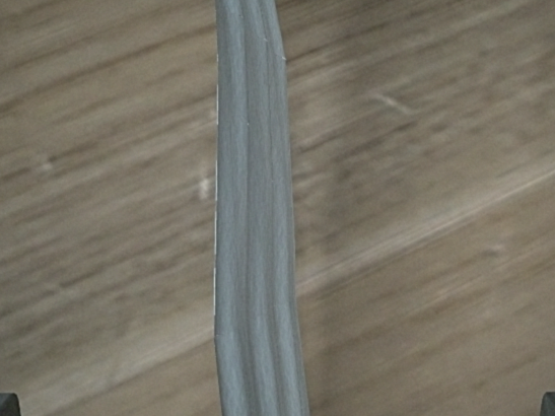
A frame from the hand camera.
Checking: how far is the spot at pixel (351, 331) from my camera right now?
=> about 7.5 inches
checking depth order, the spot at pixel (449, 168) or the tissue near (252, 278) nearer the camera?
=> the tissue near (252, 278)
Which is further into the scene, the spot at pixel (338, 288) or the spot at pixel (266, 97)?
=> the spot at pixel (338, 288)
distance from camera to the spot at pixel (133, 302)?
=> about 7.6 inches
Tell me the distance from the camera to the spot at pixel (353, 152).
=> about 8.2 inches
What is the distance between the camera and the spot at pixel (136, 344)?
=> about 7.4 inches
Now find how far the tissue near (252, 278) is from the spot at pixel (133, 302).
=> about 2.0 inches
